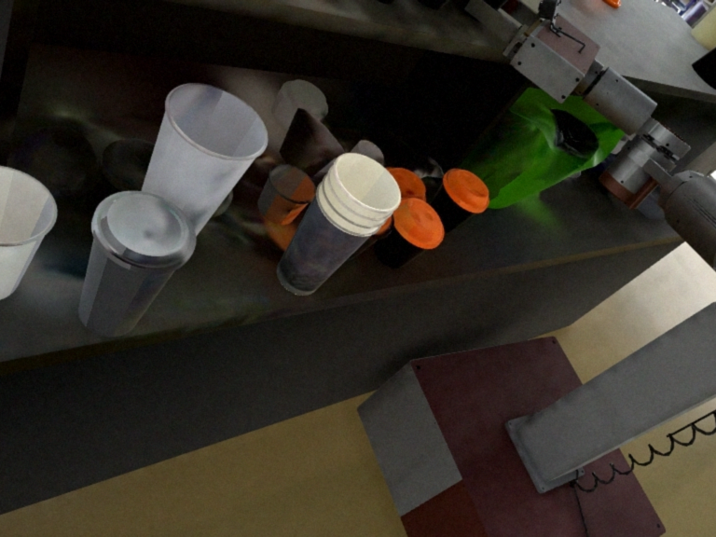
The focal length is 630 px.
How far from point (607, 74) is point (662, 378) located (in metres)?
0.68

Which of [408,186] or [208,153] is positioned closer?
[208,153]

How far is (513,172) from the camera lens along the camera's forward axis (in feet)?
3.67

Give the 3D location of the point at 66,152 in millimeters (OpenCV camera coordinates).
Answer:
(-327, -131, 733)

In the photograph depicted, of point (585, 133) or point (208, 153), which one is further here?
point (585, 133)

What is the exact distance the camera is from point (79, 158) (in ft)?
2.43

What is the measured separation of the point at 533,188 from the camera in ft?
3.86

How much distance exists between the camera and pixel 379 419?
1.56 metres

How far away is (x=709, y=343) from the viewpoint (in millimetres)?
1136

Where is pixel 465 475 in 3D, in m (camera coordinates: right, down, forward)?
(0.233, 0.448, 1.358)

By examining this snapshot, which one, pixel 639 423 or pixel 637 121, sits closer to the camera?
pixel 637 121

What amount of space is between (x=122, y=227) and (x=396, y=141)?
62.2 centimetres

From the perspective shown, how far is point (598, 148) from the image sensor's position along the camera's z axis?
1221mm

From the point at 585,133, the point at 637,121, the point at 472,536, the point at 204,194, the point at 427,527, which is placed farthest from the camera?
the point at 427,527

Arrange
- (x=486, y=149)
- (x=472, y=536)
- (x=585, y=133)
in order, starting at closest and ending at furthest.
(x=486, y=149), (x=585, y=133), (x=472, y=536)

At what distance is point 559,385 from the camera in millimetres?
1701

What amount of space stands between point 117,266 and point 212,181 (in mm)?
118

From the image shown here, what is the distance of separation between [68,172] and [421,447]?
39.29 inches

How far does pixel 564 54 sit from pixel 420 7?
0.18m

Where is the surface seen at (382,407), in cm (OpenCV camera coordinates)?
(6.1, 34.2, 155.3)

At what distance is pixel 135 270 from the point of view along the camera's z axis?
576mm

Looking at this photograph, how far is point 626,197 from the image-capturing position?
2.693ft

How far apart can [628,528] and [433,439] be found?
56.0cm
